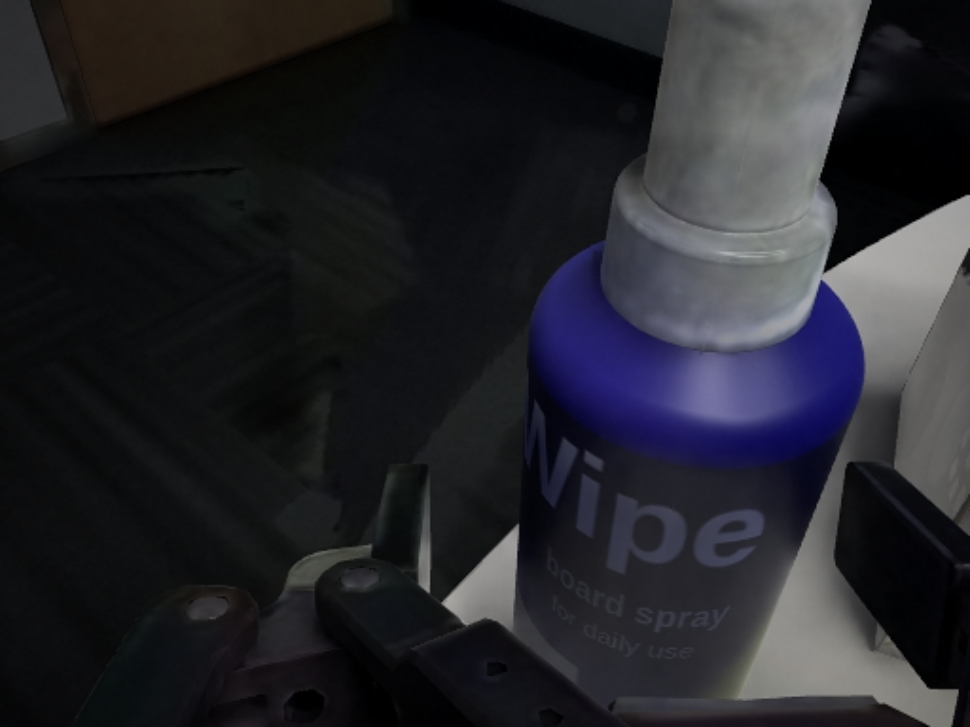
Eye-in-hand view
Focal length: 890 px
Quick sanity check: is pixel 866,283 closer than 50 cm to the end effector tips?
Yes
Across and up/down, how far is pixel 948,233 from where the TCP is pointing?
18.6 cm to the right and 0.9 cm up, then it's aligned.
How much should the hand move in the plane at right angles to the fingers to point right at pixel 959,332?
11.2 cm to the right and 0.6 cm up, then it's aligned.
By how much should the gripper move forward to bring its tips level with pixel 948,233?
That'd be 23.9 cm.
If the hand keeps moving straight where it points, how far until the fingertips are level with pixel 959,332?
Approximately 8.9 cm.
